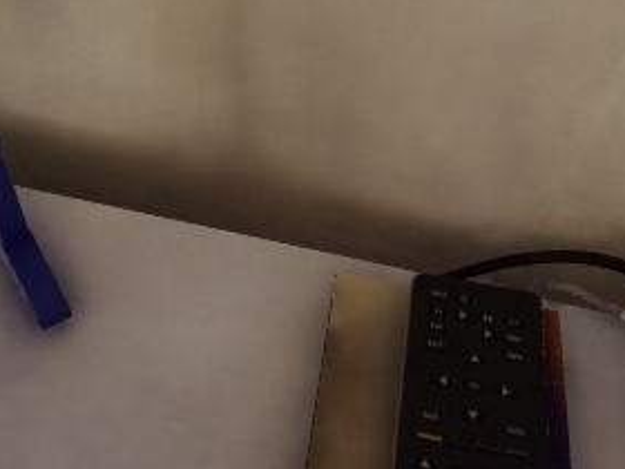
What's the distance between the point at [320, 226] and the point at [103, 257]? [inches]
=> 5.6 inches
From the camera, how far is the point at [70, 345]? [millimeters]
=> 374 millimeters
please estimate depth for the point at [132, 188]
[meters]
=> 0.507 meters
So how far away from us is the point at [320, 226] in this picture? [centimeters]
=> 49.2 centimeters
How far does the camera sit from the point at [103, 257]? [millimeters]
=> 405 millimeters
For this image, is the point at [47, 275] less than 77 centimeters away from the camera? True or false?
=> True
